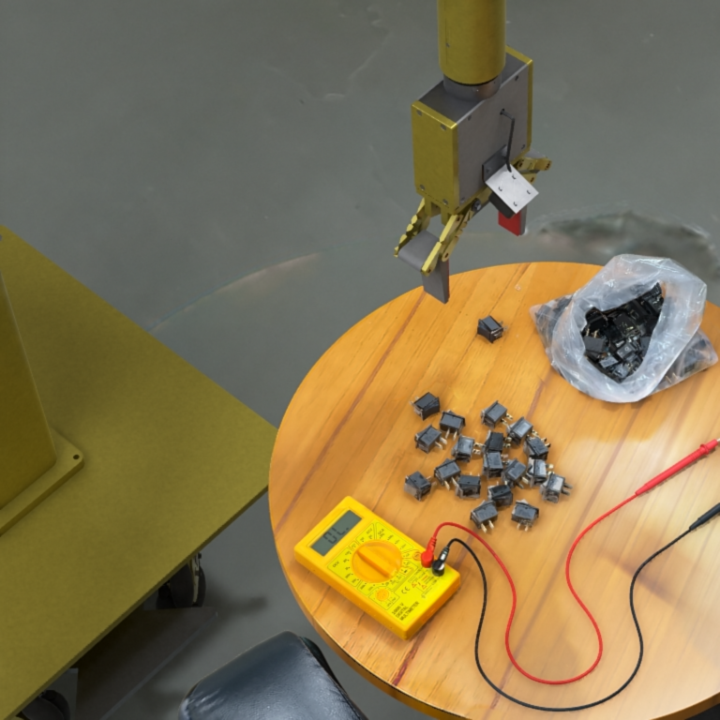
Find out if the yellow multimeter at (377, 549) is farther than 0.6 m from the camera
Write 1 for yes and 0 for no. 1
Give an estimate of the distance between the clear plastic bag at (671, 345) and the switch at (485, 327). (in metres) 0.18
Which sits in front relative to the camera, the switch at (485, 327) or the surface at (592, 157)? switch at (485, 327)
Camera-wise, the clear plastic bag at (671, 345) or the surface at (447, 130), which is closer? surface at (447, 130)
